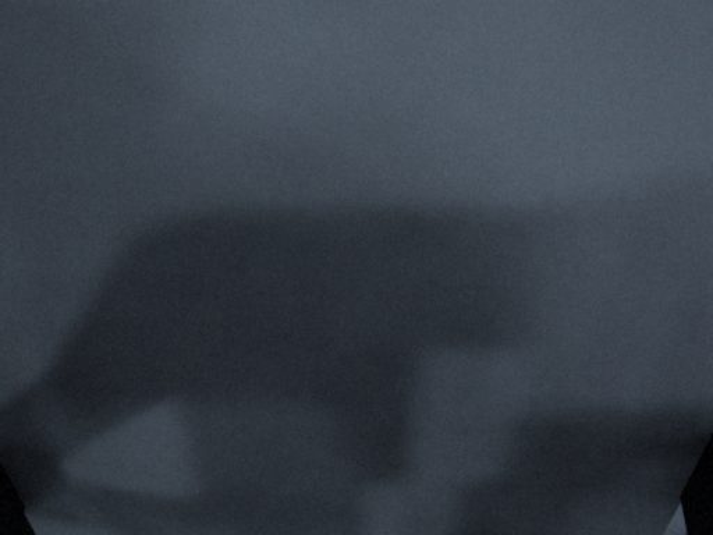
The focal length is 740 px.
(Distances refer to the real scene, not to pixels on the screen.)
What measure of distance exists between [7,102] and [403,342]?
47mm

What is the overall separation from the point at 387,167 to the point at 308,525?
0.06 metres

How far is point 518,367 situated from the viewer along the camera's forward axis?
0.09 m

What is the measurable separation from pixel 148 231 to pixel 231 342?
0.02 metres

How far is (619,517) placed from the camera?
0.11m

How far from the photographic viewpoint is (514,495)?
10.6cm

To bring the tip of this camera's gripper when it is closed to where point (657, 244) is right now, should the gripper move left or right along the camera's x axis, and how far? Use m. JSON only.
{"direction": "right", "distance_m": 0.031}

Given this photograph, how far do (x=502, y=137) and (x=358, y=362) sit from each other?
33 millimetres

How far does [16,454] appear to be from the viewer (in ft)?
0.32

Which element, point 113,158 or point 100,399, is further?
point 100,399

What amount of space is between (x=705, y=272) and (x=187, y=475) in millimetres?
70

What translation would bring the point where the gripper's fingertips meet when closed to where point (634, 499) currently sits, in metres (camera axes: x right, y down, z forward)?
(0.041, 0.008, 0.004)

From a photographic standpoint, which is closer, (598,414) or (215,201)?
(215,201)

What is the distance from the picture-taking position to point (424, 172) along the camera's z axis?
7.0 cm

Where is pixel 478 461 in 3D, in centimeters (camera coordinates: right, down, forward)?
(1.7, 2.6, 10.1)

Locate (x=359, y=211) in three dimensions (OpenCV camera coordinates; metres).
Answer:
(0.000, -0.006, 0.073)

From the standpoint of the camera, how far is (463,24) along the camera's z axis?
0.198 ft

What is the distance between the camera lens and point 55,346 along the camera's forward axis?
85mm

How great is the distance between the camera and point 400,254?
7.6 centimetres

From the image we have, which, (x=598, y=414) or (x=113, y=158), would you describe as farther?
(x=598, y=414)

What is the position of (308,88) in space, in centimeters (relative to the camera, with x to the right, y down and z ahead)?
(-0.4, -1.5, 6.4)

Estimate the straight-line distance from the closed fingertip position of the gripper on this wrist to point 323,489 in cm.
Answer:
0.7

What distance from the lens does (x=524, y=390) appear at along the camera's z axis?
0.298 ft

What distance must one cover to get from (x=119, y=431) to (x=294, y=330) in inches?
1.17
